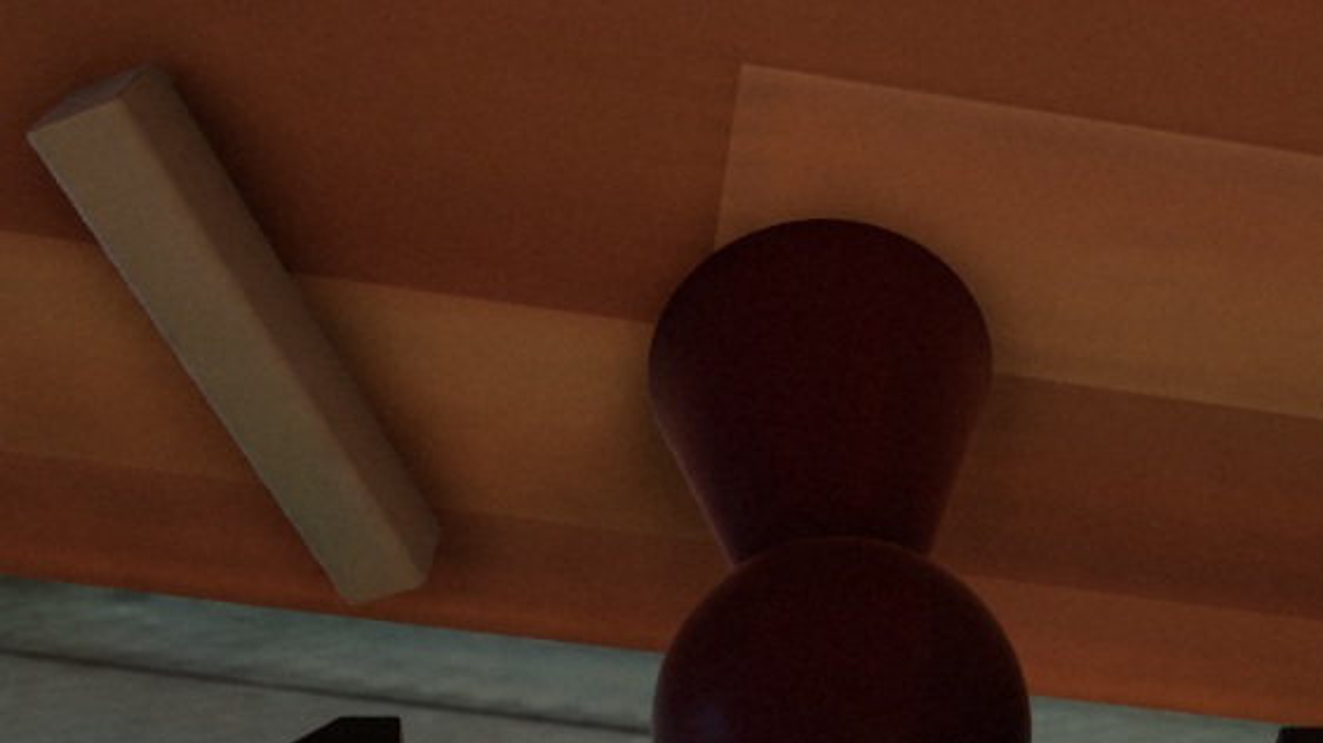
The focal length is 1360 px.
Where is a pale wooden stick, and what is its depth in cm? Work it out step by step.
Pixel: (222, 330)
Endpoints: (84, 87), (425, 583)
Span in pixels = √((425 − 84)² + (583 − 87)²) = 602 px
Actual span ≈ 6.3 cm
Distance from the camera = focal length × actual span ÷ span in pixels = 1360 × 6.3 ÷ 602 = 14.2 cm
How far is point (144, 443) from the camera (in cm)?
16.4
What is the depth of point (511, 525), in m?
0.171
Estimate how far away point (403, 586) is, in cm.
16.1
